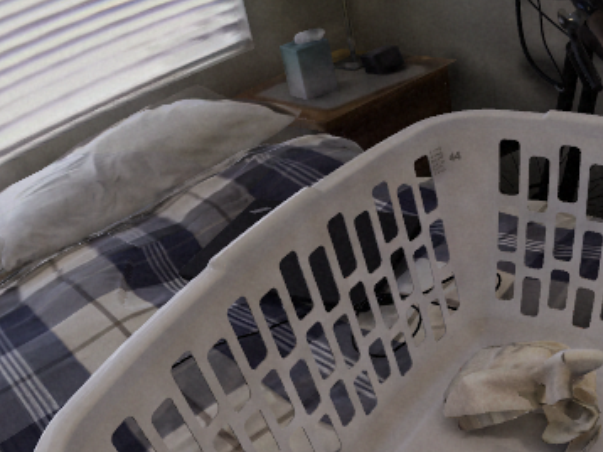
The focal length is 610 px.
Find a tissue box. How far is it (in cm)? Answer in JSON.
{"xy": [317, 80], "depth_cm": 165.0}
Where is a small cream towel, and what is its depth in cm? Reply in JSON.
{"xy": [502, 368], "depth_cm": 54.1}
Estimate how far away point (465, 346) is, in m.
0.69
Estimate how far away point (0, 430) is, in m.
0.68
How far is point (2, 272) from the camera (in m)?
1.19
